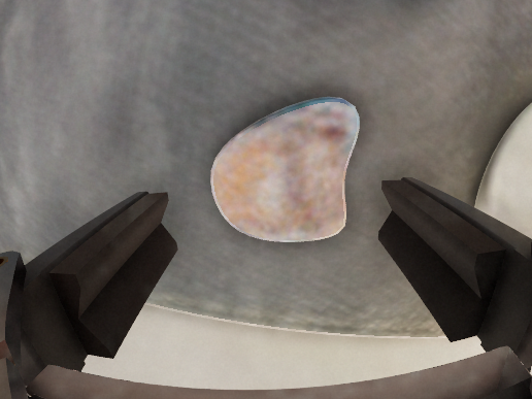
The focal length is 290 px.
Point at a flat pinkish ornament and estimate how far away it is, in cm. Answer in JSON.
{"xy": [299, 164], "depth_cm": 10.8}
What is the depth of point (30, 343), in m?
0.034
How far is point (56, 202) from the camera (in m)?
0.114
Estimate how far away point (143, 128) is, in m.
0.102
